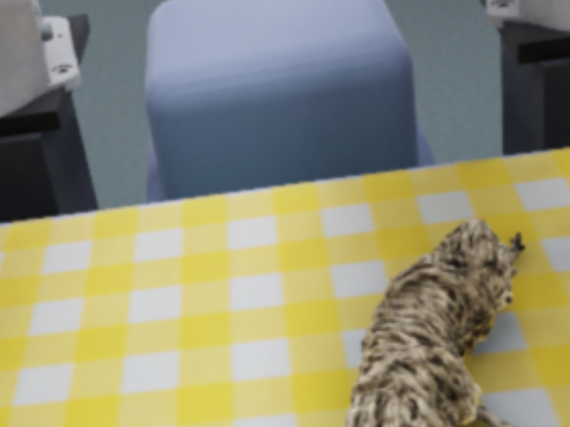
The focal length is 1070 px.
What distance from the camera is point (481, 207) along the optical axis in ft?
2.01

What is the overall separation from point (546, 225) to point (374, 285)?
0.329 ft

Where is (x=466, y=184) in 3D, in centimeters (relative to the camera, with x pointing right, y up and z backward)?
(10.3, 1.6, -63.4)

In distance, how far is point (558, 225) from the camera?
59.1 cm

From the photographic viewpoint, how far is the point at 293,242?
1.988 feet

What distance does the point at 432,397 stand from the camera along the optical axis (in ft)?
1.46

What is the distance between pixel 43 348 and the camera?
1.804ft

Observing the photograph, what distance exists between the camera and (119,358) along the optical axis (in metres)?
0.54

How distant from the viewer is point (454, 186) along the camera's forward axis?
63.3 centimetres

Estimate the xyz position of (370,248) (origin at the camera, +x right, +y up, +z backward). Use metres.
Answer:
(0.046, -0.019, -0.593)

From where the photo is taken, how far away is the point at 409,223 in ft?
2.00

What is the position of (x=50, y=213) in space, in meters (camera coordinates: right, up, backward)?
(-0.180, 0.000, -0.811)

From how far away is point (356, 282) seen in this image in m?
0.57

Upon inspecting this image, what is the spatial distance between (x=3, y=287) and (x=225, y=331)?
143 millimetres
